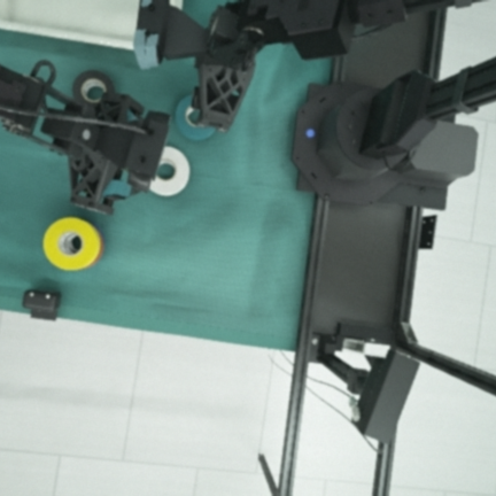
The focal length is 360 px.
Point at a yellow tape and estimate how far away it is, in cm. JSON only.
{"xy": [93, 243], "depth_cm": 53.1}
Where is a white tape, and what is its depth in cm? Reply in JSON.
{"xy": [178, 183], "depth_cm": 58.6}
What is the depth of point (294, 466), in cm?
60.4
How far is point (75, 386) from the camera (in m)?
1.297
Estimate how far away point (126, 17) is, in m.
0.595
